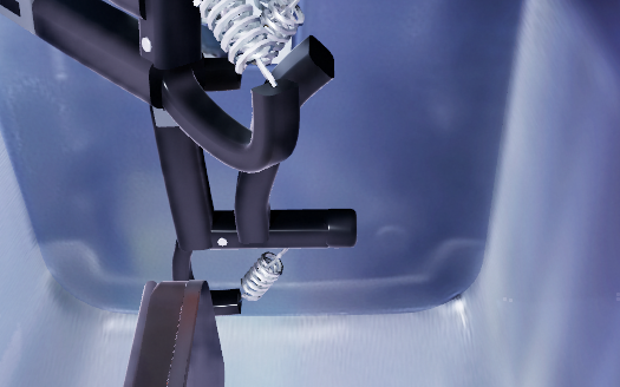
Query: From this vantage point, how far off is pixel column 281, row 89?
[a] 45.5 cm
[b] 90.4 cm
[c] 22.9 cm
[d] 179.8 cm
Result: [c]
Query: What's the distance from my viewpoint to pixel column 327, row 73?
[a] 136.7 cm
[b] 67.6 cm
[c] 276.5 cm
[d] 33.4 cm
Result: [d]
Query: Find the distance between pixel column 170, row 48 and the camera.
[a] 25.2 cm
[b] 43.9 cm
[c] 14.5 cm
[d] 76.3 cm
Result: [a]
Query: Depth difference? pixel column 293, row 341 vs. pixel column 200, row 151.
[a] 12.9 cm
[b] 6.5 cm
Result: [b]
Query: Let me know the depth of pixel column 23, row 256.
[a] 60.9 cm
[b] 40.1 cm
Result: [b]
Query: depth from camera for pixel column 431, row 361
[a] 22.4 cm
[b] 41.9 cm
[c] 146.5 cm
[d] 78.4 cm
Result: [b]
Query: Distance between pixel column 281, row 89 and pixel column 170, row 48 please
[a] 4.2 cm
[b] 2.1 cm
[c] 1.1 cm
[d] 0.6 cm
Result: [a]
